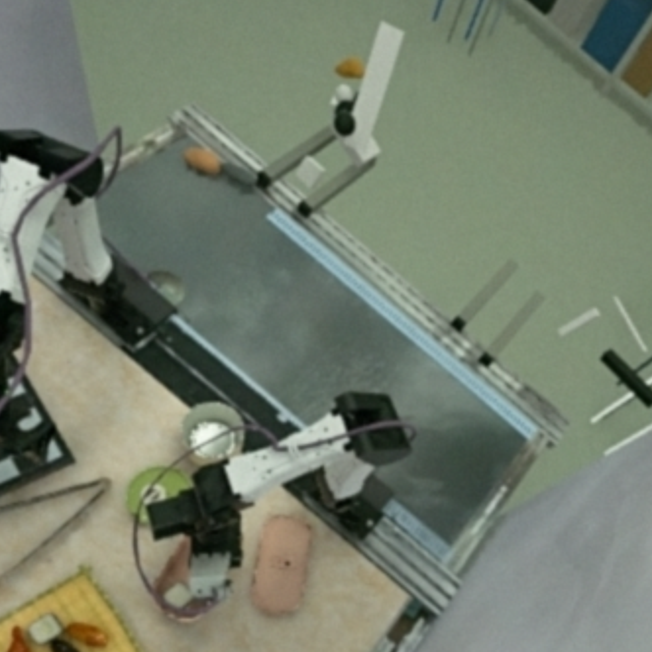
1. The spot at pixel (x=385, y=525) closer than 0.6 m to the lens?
no
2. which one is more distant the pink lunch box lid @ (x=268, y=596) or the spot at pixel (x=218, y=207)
the spot at pixel (x=218, y=207)
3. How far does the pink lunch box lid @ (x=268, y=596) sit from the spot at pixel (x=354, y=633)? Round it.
0.2 m
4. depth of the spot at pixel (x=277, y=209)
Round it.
1.6 m
